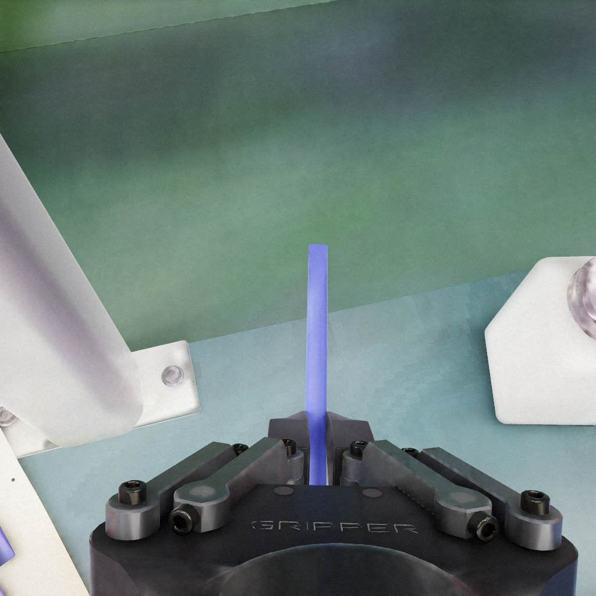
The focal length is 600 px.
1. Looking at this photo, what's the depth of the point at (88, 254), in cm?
35.4 cm.
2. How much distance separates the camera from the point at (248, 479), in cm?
13.3 cm.
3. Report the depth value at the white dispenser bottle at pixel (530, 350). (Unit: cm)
26.6 cm.
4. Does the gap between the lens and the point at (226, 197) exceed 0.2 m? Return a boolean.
True
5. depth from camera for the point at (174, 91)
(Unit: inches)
16.3 in.
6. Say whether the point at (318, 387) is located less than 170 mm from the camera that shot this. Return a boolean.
False
